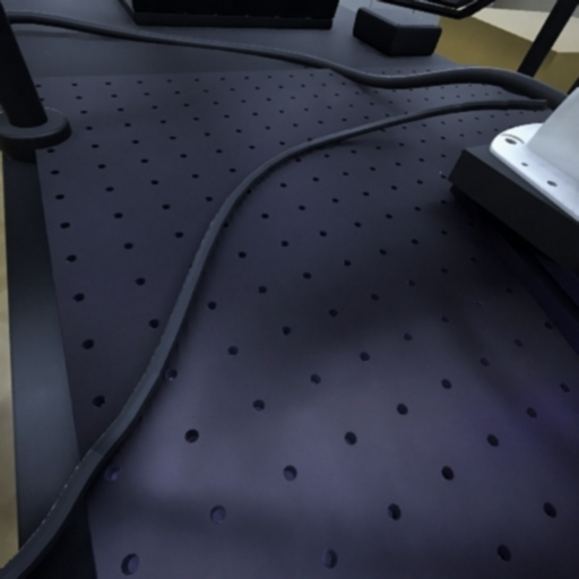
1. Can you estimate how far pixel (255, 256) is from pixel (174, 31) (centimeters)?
50.1
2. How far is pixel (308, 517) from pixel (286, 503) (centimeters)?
0.9
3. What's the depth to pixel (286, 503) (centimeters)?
12.7
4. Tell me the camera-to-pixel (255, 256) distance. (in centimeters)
20.8
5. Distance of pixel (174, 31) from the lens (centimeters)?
50.9
